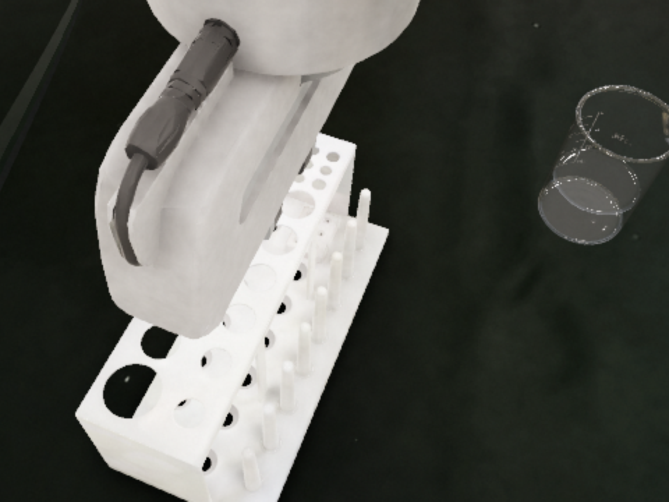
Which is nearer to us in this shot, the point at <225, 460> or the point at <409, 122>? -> The point at <225, 460>
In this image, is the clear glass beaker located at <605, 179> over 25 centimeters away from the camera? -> Yes
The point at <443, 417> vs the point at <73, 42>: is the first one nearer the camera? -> Yes
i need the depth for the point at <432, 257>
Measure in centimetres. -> About 53.3 centimeters
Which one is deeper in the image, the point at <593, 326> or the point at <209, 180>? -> The point at <593, 326>
